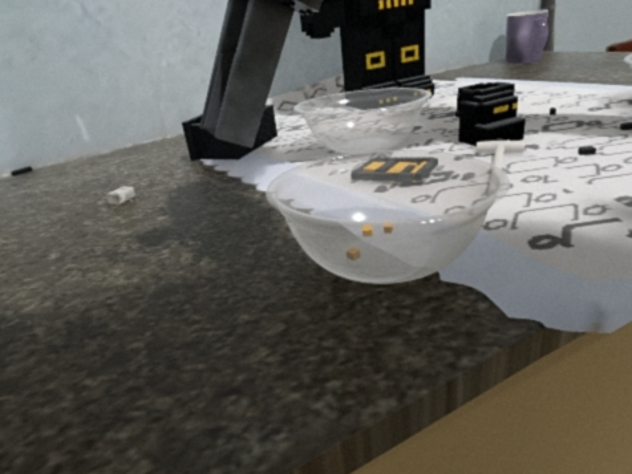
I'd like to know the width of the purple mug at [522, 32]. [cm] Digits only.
8.2
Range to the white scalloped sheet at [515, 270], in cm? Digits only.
28.7
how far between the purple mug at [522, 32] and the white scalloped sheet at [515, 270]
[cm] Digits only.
83.9
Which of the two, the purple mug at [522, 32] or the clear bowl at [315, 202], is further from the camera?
purple mug
